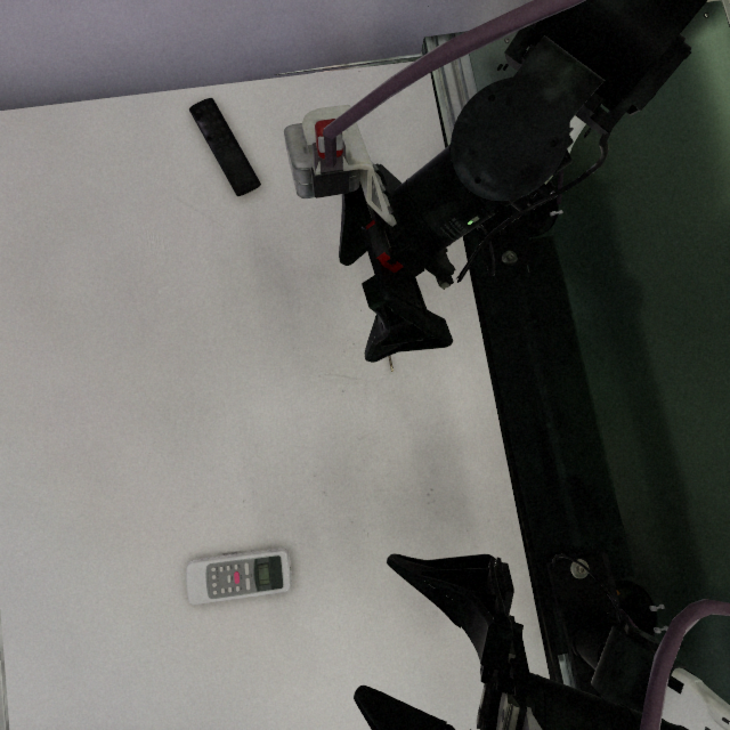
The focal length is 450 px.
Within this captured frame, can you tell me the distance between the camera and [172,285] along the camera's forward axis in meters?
0.642

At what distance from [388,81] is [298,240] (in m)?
0.489

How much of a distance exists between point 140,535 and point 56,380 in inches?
9.59

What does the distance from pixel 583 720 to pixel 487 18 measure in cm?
88.6

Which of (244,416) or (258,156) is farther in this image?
(258,156)

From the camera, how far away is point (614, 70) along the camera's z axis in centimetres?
24.7

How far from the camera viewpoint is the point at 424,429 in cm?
63.8

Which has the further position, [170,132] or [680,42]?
[170,132]

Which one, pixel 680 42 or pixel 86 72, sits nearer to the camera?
pixel 680 42

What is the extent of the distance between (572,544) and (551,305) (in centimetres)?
34.7

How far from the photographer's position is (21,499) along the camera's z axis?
597 millimetres

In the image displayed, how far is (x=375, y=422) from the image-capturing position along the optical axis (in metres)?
0.635

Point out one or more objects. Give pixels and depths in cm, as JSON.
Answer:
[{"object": "black remote control", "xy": [216, 137], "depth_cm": 65.7}, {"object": "white remote control", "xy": [202, 581], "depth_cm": 58.2}]

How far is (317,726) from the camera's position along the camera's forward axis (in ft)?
1.916

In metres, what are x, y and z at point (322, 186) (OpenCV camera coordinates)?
(-0.025, -0.106, 0.264)

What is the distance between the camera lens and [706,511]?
0.644 meters

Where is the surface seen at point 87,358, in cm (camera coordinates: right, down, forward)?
(-38.8, -0.9, 62.3)

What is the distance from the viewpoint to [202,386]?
62.8cm
